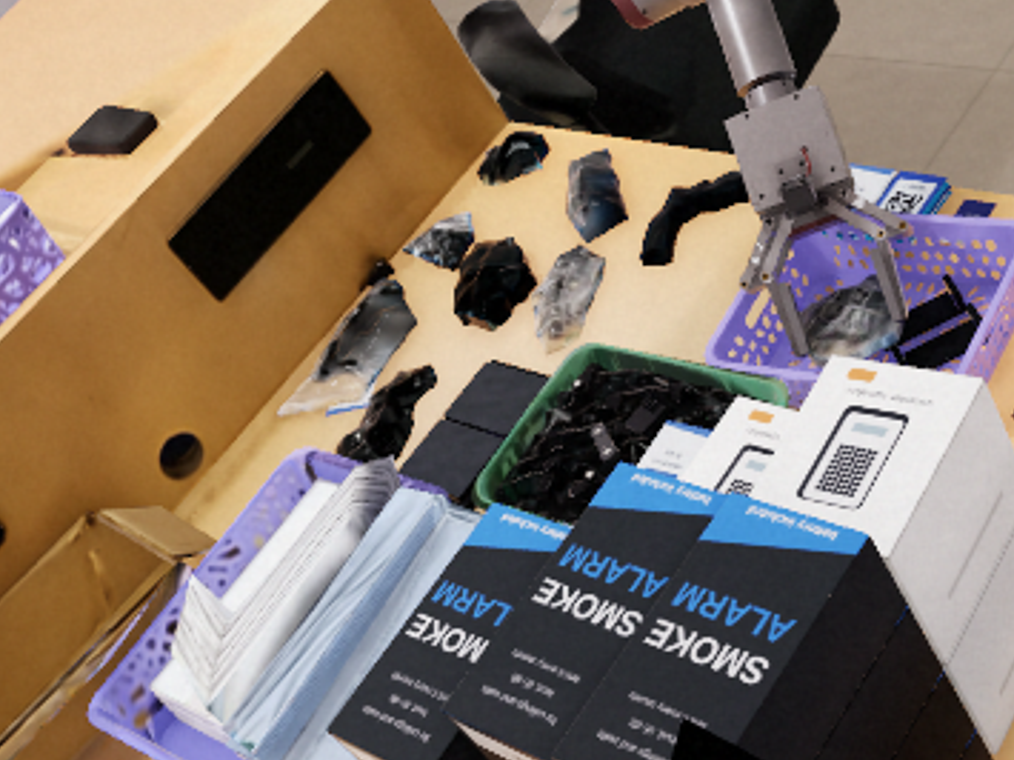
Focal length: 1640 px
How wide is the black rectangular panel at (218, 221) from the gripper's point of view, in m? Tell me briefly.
Close to 0.08 m.
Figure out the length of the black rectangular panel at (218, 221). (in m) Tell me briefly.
Roughly 0.24 m at its longest.
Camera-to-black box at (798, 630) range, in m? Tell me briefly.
Close to 0.85 m.
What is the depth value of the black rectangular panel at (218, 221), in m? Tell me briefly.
I'd say 1.58 m.
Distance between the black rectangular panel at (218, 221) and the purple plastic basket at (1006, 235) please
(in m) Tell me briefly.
Just about 0.76 m.
